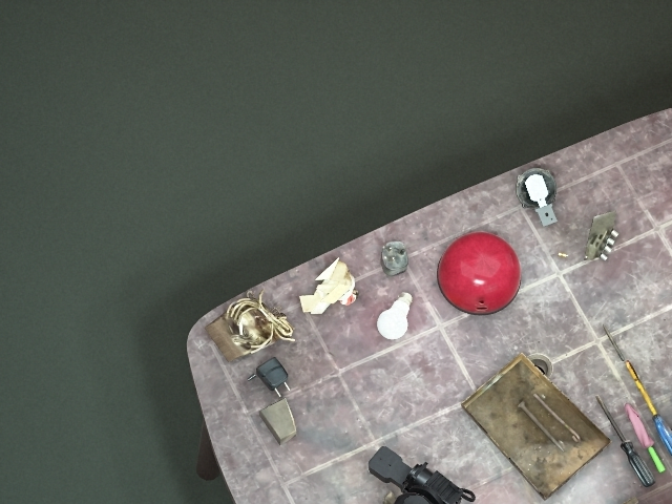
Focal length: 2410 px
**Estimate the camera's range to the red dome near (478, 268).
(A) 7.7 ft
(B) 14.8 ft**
B

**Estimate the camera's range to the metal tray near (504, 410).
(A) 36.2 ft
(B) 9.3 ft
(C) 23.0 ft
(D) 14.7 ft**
D

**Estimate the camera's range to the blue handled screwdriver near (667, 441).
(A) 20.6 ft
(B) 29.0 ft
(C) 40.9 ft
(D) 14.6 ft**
D

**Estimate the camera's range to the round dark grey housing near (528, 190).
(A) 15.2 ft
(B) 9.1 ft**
A

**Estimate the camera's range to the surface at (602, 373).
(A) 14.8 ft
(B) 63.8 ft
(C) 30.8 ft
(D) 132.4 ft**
A

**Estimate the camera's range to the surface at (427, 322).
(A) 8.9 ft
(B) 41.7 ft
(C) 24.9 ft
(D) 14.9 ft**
D

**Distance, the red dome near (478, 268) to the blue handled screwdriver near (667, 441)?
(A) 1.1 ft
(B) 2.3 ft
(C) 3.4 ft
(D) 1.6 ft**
D

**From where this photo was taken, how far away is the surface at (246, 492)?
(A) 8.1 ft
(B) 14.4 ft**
B

